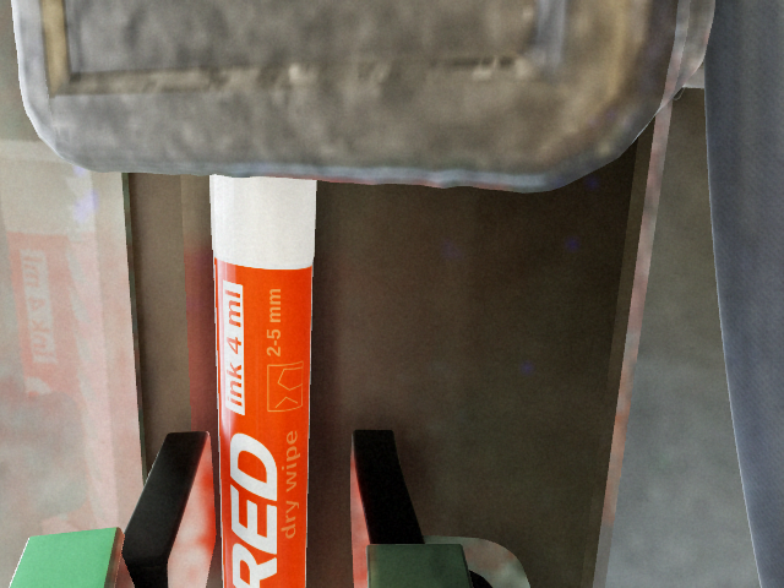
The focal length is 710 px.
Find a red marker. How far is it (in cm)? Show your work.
Location: (273, 395)
Edges: (217, 381), (309, 381)
Size in the image = 309 - 217 = 92 px
True size ≈ 1.6 cm
Distance from the camera = focal length · true size / size in the image = 710 · 1.6 / 92 = 12.3 cm
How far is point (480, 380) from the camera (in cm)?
11.4
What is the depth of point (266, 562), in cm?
12.2
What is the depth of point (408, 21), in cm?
4.3
